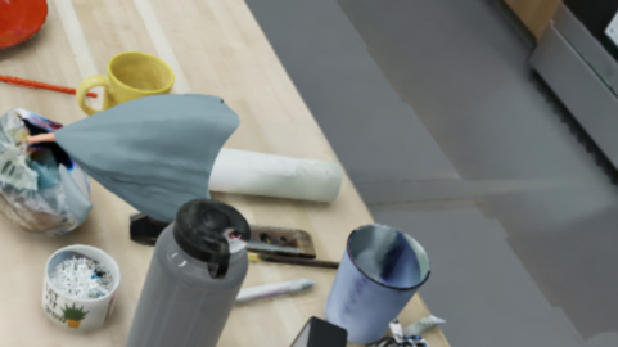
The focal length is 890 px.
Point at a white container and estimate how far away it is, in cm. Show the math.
Location: (67, 297)
Edge pixels: (76, 330), (86, 245)
Size in pixels = √((86 − 76)² + (330 − 245)²) = 86 px
True size ≈ 9.3 cm
Distance = focal length × true size / size in pixels = 890 × 9.3 / 86 = 96.2 cm
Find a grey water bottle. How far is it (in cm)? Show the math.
Location: (168, 305)
Edge pixels: (140, 297), (224, 327)
Size in pixels = √((224 − 140)² + (327 − 297)²) = 89 px
True size ≈ 8.9 cm
Distance = focal length × true size / size in pixels = 890 × 8.9 / 89 = 89.0 cm
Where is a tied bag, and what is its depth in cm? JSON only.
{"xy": [156, 177], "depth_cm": 96.7}
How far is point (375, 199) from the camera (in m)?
2.817
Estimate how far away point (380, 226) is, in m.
1.024
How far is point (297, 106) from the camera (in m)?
1.349
